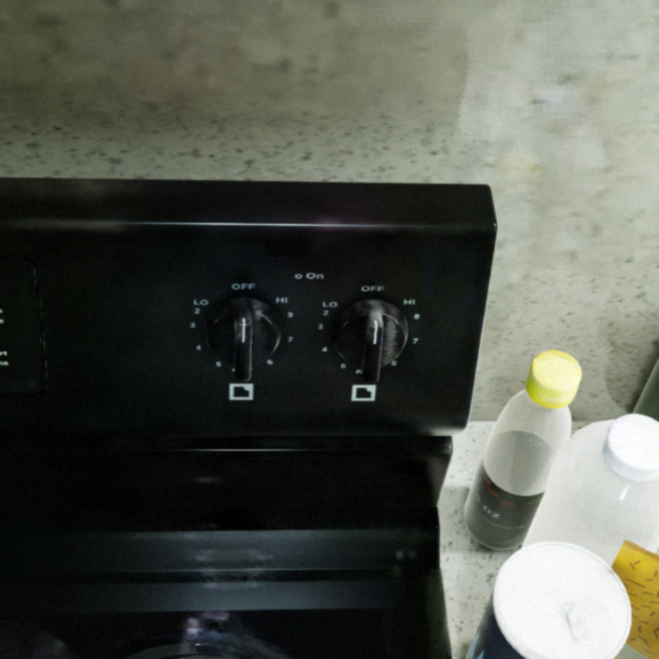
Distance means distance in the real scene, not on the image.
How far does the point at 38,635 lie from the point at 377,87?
1.392 ft

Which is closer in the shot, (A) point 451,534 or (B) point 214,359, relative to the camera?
(B) point 214,359

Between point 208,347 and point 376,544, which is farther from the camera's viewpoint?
point 376,544

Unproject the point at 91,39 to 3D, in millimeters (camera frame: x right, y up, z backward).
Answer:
(-132, 161, -701)

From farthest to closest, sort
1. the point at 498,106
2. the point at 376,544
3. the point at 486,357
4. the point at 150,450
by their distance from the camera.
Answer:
the point at 486,357 > the point at 376,544 > the point at 150,450 > the point at 498,106

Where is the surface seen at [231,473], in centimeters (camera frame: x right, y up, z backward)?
(-6.6, -9.6, -84.8)

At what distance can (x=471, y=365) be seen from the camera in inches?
30.05

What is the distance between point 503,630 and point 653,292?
0.917 feet

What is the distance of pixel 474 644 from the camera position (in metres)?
0.845

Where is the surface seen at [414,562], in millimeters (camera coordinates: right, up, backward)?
(59, -163, -885)

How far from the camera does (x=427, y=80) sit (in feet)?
2.416

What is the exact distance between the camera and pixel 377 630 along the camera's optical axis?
86.6 cm

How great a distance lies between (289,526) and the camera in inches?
34.68

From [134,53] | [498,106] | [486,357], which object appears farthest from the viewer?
[486,357]

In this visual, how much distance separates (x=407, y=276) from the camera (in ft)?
2.375

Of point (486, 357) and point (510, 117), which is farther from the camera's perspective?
point (486, 357)

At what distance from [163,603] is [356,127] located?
34.9 centimetres

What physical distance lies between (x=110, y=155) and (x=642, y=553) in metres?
0.408

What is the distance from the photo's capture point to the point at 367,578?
0.879 meters

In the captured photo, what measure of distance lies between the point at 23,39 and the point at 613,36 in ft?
1.083

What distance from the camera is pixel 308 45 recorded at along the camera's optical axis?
0.711 m

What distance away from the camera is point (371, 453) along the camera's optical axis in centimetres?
83.9

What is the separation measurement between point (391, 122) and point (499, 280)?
17.4 centimetres
